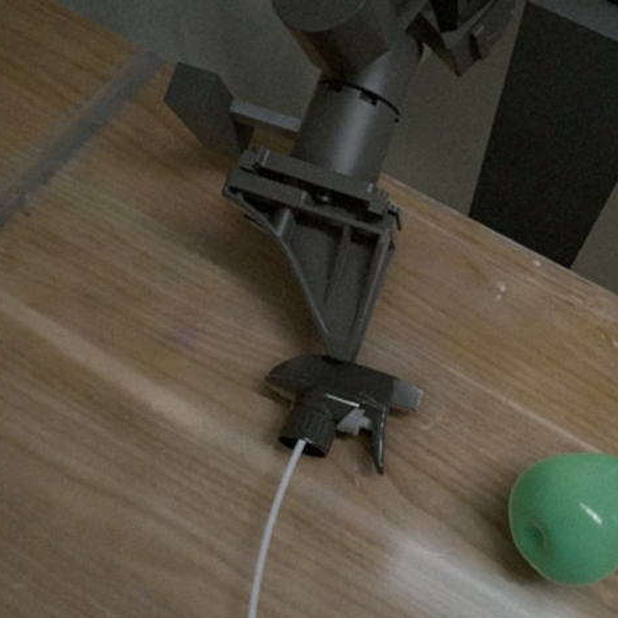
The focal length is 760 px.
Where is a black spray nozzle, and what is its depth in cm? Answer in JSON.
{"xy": [324, 406], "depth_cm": 43.8}
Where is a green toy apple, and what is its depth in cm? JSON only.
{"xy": [571, 542], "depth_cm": 38.2}
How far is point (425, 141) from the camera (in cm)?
166.9
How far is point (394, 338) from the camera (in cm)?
49.4
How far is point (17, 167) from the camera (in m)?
0.528
